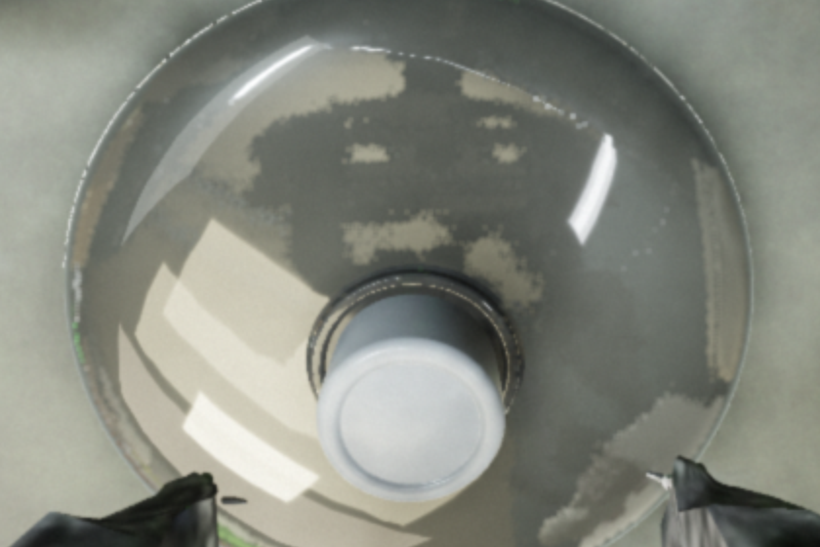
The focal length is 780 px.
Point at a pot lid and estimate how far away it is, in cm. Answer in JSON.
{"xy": [418, 354], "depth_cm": 10.4}
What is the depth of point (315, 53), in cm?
11.1
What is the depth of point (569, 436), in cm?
12.8
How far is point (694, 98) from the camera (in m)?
0.126
